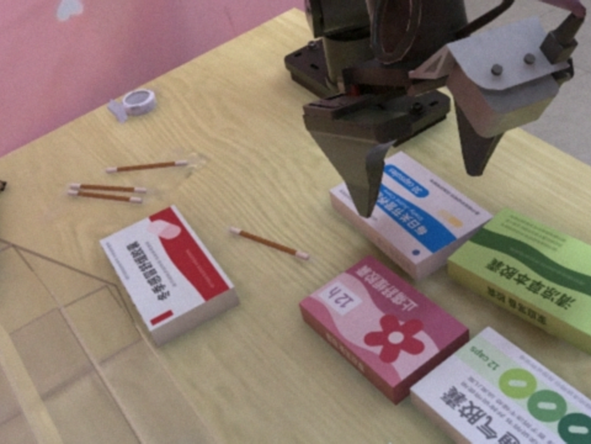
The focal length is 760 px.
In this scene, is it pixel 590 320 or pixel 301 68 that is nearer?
pixel 590 320

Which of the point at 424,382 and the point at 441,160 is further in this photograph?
the point at 441,160

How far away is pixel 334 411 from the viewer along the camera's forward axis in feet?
1.65

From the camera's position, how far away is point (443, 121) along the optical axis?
722 millimetres

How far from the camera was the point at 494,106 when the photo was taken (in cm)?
37.0

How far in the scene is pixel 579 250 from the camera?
54.0 centimetres

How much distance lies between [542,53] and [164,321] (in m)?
0.33

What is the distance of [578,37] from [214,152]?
172.9cm

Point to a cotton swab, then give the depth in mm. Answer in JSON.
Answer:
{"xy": [228, 227], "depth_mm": 660}

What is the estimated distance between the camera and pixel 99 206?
2.373 feet

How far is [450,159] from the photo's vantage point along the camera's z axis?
67.7 centimetres

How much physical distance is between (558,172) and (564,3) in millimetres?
318

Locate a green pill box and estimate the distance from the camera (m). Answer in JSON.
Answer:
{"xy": [518, 255], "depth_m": 0.548}

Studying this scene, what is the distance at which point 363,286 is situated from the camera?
554mm

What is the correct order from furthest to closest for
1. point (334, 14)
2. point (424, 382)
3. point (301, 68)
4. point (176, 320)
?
1. point (301, 68)
2. point (334, 14)
3. point (176, 320)
4. point (424, 382)

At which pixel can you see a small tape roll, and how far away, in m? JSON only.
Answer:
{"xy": [138, 107], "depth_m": 0.826}

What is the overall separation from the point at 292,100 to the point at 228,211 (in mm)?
176

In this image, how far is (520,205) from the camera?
616 millimetres

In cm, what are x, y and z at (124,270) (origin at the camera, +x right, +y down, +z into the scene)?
(-13.7, 3.9, 61.8)

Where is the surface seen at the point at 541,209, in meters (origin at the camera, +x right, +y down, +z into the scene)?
(0.198, -0.010, 0.608)
